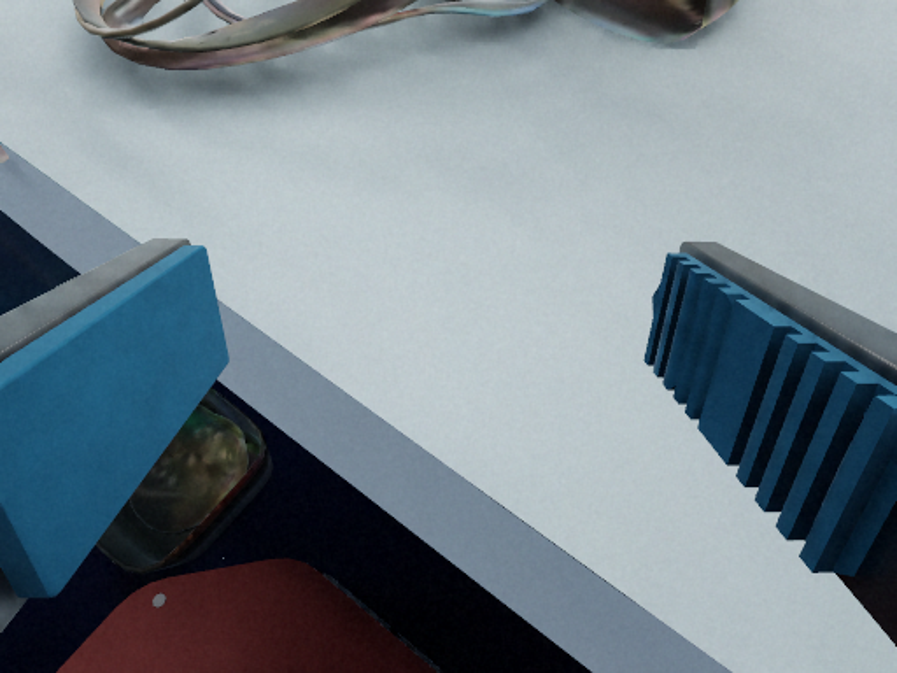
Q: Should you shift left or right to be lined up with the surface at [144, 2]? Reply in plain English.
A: I'd say left.
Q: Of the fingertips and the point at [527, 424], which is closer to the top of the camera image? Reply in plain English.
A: The fingertips are closer to the top edge than the point at [527, 424].
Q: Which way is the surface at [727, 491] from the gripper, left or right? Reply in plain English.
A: Hmm, right.
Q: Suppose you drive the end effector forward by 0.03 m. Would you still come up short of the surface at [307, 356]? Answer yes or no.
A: Yes.
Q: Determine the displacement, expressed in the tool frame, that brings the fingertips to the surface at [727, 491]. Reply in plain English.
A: Move 0.094 m to the right, 0.084 m down and 0.040 m forward.
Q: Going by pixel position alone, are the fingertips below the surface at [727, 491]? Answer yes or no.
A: No.
